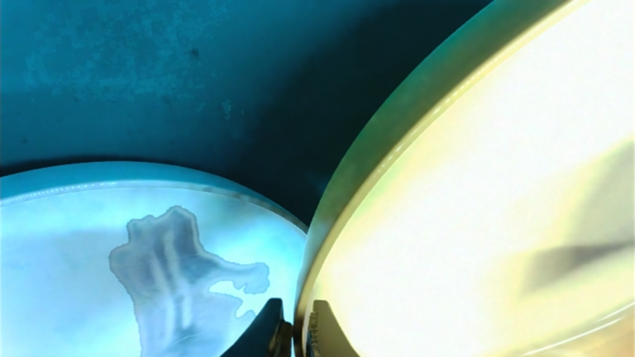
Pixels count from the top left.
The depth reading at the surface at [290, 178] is 21.4 centimetres.
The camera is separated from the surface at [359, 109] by 20.1 centimetres.
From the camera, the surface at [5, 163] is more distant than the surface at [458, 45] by 7.3 centimetres.
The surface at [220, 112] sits 18.7 centimetres from the camera.
